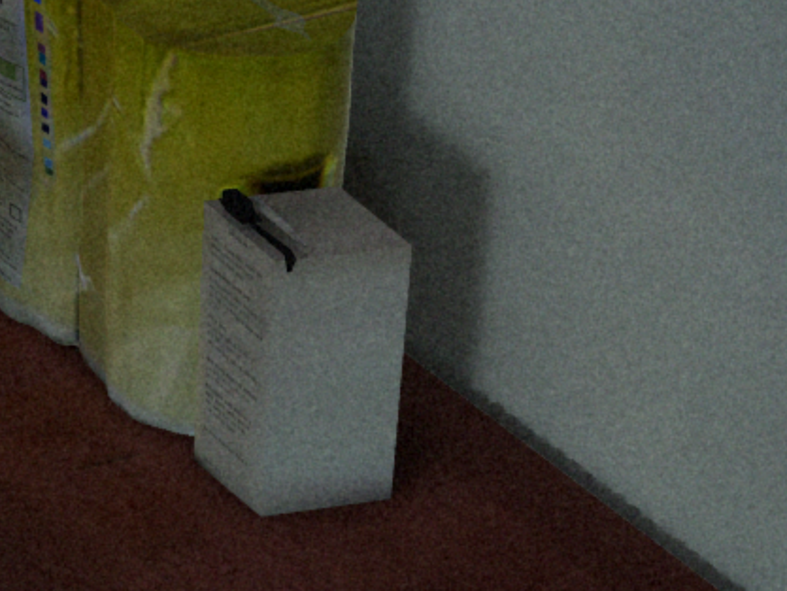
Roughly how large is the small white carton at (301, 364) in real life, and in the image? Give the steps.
Real size ≈ 15.8 cm
Endpoints: (295, 511), (309, 189)
Size in the image = √((309 − 295)² + (511 − 189)²) = 322 px
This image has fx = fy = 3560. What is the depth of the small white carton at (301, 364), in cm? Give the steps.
Depth = focal length × real size / size in the image = 3560 × 15.8 / 322 = 174.7 cm
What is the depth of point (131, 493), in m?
1.704
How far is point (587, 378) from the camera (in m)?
1.725
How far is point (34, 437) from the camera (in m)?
1.736
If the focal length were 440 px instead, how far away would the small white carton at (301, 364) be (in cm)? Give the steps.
Depth = focal length × real size / size in the image = 440 × 15.8 / 322 = 21.6 cm
